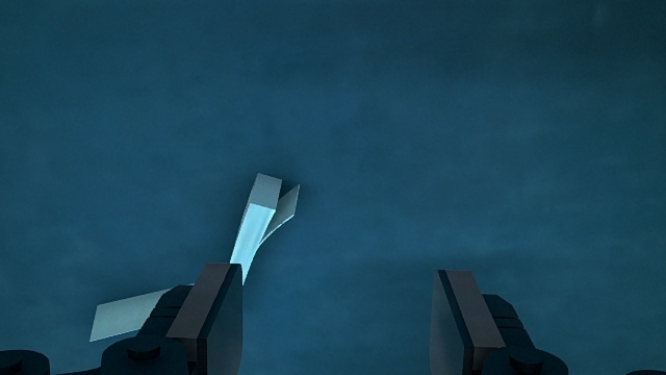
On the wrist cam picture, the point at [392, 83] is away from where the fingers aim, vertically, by 0.031 m up.
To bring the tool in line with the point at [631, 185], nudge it right.
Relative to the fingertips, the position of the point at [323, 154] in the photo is higher.
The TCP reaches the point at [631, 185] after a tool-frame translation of 0.110 m right, 0.010 m down and 0.145 m forward.
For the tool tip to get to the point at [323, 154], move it 0.007 m left, 0.003 m up and 0.141 m forward.
